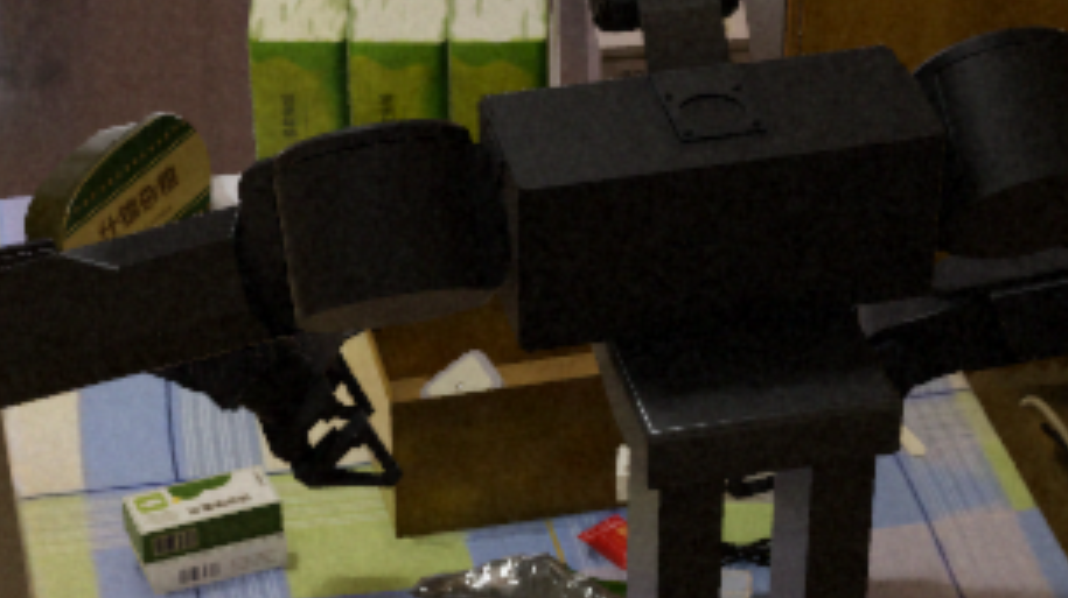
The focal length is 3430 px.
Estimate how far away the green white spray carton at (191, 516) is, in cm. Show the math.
Physical span: about 12.1 cm
Edges: (126, 532), (277, 496)
Span in pixels = sqrt((277 - 126)^2 + (532 - 496)^2) = 155 px
Depth = focal length * physical span / span in pixels = 3430 * 12.1 / 155 = 267.8 cm
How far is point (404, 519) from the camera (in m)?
2.734
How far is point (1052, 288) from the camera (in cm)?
243.0
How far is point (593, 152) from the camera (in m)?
2.016
